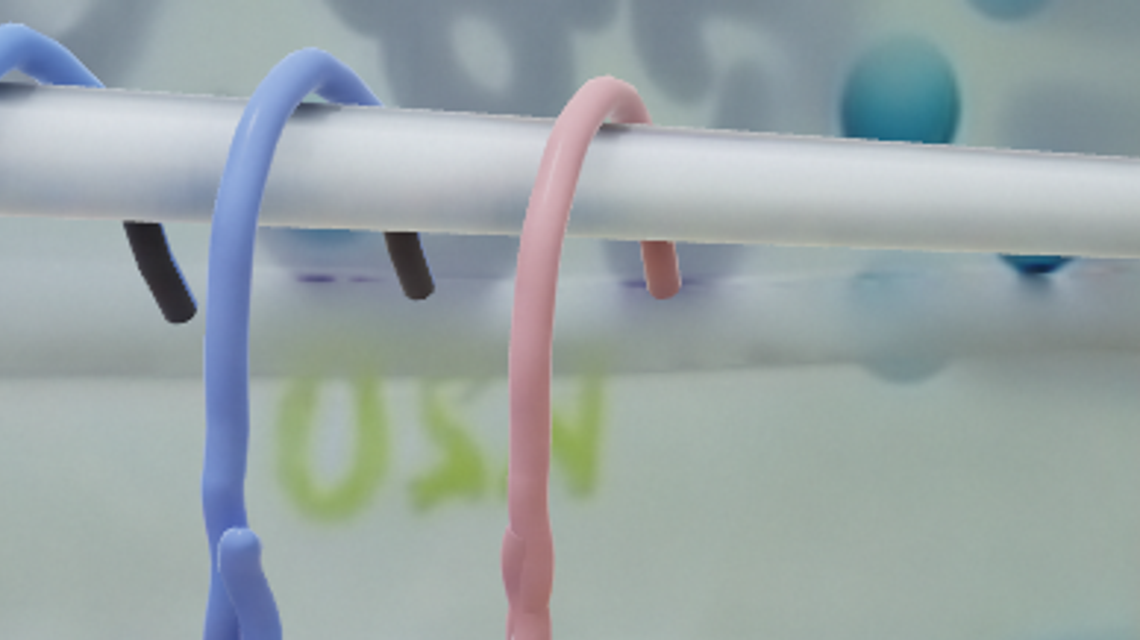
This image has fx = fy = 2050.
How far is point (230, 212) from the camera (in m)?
0.186
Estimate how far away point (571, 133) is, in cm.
20.5
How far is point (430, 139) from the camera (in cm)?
20.4
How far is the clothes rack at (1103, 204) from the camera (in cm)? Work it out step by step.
Physical size ≈ 1.2 cm
Edges: (910, 249), (914, 143)
Size in pixels = √((914 - 910)² + (249 - 143)²) = 106 px
Depth = focal length × physical size / size in pixels = 2050 × 1.2 / 106 = 23.2 cm
